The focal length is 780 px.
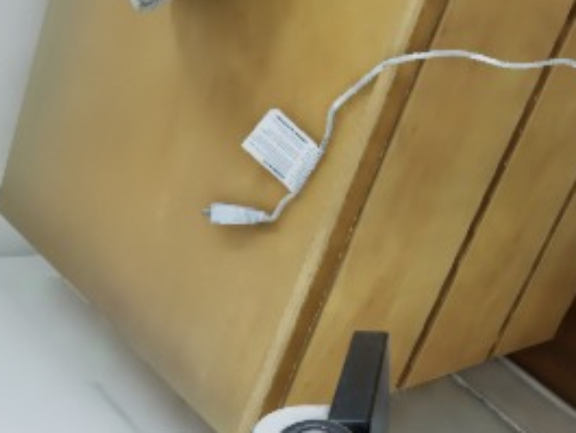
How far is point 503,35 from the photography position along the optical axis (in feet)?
2.354

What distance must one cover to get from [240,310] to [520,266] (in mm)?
441

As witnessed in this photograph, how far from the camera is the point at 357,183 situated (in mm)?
703

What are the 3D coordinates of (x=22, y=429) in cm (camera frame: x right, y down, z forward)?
(-27.4, 22.6, 87.4)

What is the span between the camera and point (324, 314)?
74.8 cm

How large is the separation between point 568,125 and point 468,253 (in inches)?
7.81

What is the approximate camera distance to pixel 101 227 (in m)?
0.896

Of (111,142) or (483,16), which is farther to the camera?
(111,142)

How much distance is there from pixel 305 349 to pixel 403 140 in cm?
22.3

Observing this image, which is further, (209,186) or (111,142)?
(111,142)

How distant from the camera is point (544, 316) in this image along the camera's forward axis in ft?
3.828

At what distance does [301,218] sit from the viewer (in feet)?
2.264

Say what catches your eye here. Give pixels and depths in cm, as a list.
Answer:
- white cord label [298,155]: 68.2 cm

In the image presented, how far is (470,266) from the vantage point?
0.906 m

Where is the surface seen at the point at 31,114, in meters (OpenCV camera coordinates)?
(-0.294, -0.119, 0.991)

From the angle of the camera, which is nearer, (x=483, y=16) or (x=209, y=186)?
(x=483, y=16)

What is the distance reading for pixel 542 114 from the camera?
842 mm

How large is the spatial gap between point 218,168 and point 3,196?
39.1 cm
